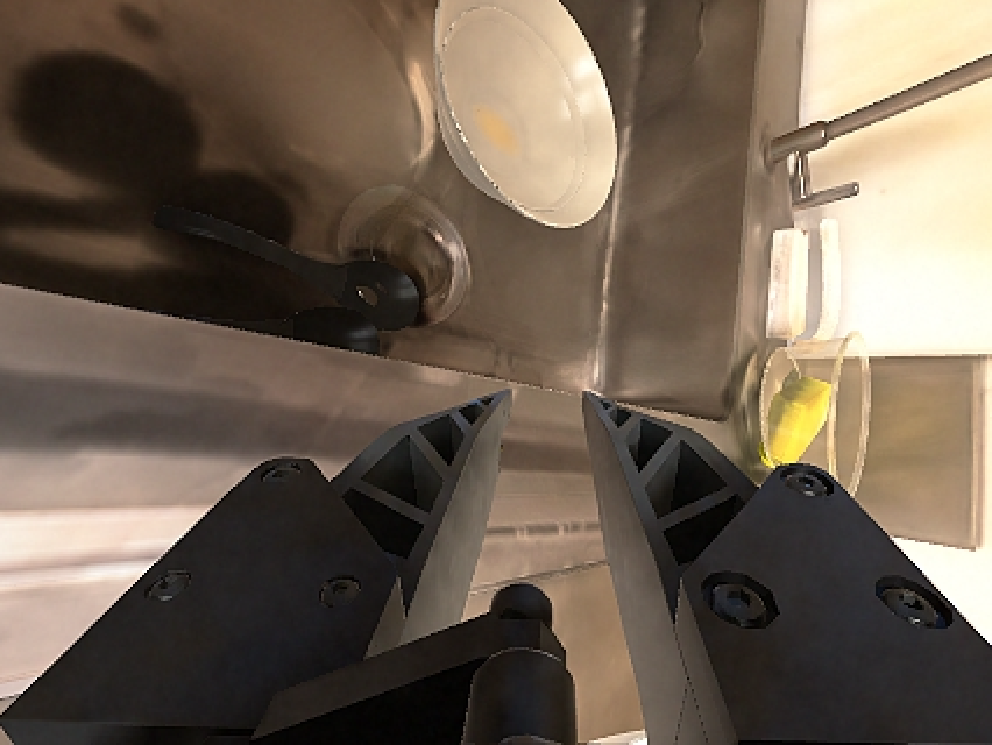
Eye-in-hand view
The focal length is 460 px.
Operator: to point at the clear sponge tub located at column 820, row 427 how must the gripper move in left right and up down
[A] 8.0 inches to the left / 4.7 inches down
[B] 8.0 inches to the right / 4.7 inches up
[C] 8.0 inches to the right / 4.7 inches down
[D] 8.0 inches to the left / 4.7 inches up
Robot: [C] 8.0 inches to the right / 4.7 inches down
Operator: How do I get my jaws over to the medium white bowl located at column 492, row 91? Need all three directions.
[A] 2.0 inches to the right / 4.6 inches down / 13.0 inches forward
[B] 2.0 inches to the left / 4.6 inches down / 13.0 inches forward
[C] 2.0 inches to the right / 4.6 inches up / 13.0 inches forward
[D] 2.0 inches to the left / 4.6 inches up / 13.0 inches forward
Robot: [D] 2.0 inches to the left / 4.6 inches up / 13.0 inches forward
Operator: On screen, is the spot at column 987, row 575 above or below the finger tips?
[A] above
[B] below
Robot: [B] below
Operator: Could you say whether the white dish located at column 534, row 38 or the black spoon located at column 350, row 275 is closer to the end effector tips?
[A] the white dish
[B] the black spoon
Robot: [B] the black spoon
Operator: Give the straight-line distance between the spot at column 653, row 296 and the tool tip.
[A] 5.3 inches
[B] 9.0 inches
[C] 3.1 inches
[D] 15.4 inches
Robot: [D] 15.4 inches
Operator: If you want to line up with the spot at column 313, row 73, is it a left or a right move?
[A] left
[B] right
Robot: [A] left
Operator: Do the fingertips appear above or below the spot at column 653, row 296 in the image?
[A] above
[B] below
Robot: [B] below
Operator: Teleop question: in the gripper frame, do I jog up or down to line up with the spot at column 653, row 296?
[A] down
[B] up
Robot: [A] down
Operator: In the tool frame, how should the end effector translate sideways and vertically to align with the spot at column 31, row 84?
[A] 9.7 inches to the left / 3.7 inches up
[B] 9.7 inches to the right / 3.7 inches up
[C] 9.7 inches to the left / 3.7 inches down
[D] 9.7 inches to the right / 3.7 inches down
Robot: [A] 9.7 inches to the left / 3.7 inches up
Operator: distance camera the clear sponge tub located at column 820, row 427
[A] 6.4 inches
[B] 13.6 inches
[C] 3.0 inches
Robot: [B] 13.6 inches
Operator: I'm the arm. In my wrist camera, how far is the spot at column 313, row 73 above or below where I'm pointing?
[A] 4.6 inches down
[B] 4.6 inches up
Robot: [B] 4.6 inches up
